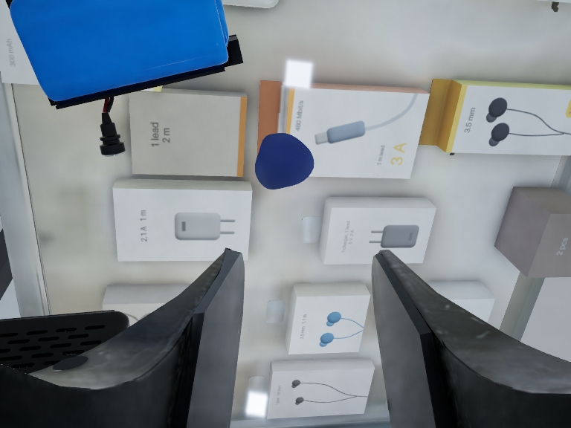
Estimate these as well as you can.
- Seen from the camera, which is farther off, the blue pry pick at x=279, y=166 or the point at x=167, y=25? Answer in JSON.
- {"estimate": "blue pry pick at x=279, y=166"}
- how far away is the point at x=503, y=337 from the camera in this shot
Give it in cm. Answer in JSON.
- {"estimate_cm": 8.4}
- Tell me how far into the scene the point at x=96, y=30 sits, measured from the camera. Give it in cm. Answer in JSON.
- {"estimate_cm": 17.0}
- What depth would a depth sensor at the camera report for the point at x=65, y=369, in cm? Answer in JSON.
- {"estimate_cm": 7.3}
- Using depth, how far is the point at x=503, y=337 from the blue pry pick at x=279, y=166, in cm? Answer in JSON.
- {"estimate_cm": 15.5}
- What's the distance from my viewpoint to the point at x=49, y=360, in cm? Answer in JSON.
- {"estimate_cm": 21.9}
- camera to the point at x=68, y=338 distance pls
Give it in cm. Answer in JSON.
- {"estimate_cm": 23.3}
